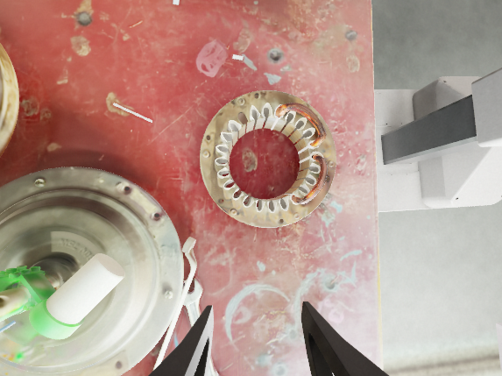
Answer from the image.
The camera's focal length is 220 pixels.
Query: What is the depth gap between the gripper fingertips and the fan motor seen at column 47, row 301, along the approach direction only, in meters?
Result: 0.020 m
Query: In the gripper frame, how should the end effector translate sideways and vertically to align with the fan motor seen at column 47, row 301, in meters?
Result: Left: 0.143 m, down: 0.014 m
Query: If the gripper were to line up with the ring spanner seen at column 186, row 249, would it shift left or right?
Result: Left
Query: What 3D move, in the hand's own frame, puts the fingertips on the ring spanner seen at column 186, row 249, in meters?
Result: Left: 0.072 m, down: 0.032 m, forward: 0.107 m
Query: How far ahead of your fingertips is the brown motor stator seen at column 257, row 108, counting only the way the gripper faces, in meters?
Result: 0.152 m
